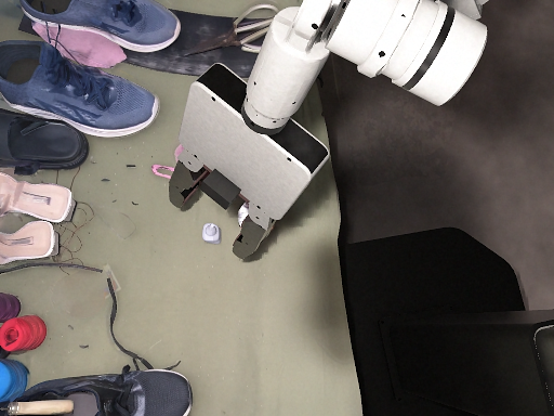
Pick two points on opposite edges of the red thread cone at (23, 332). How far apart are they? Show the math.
Physical size ≈ 4.6 cm
Opposite edges: (23, 316), (23, 349)
Size in the image = 349 - 316 = 33 px
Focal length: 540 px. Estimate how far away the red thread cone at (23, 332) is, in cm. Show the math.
Distance = focal length × physical size / size in the image = 540 × 4.6 / 33 = 75.3 cm
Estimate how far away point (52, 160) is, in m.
0.859
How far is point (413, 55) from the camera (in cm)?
37.5
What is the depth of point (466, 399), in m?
0.844
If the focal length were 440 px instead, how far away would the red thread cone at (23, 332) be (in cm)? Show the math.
Distance = focal length × physical size / size in the image = 440 × 4.6 / 33 = 61.3 cm
